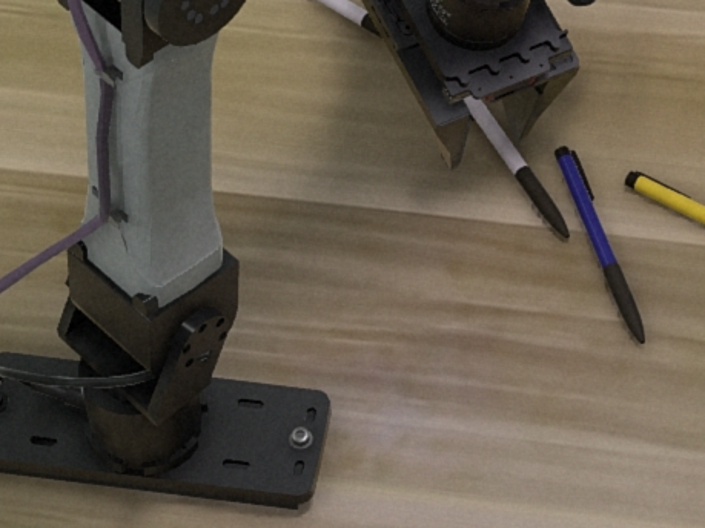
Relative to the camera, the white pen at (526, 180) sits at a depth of 1.7 m.
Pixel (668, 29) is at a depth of 1.7 m.
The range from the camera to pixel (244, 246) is 1.7 m.
